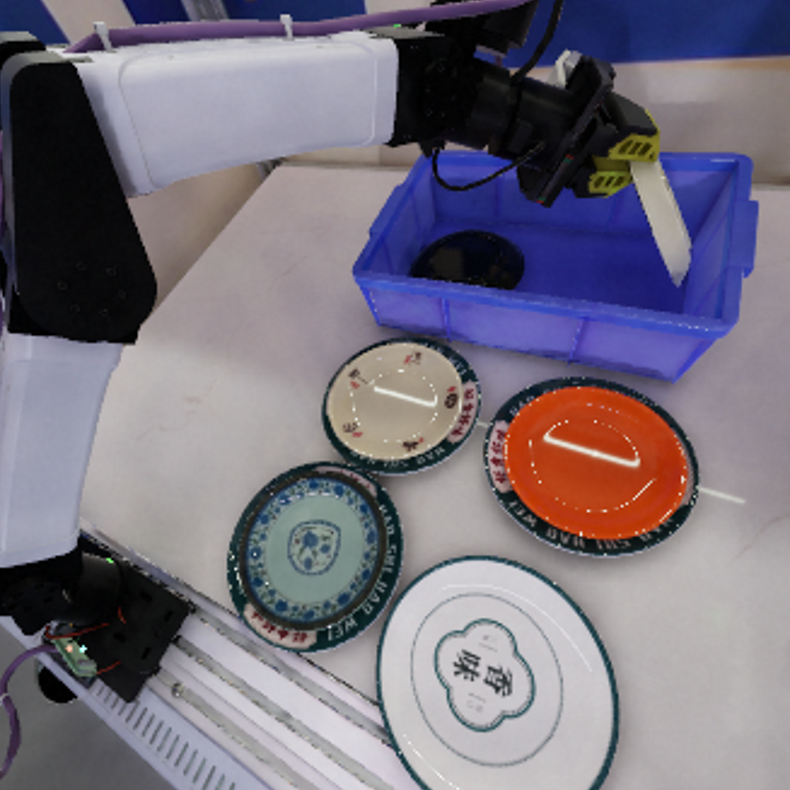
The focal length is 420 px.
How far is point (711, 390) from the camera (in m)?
0.420
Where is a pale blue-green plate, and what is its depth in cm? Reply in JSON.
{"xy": [334, 520], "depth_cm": 42.9}
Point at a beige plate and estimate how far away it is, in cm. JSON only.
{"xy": [414, 382], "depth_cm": 49.0}
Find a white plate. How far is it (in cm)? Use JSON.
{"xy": [496, 684], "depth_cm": 33.5}
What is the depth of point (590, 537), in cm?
35.3
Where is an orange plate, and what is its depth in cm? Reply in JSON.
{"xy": [617, 474], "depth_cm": 38.7}
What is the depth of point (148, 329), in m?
0.677
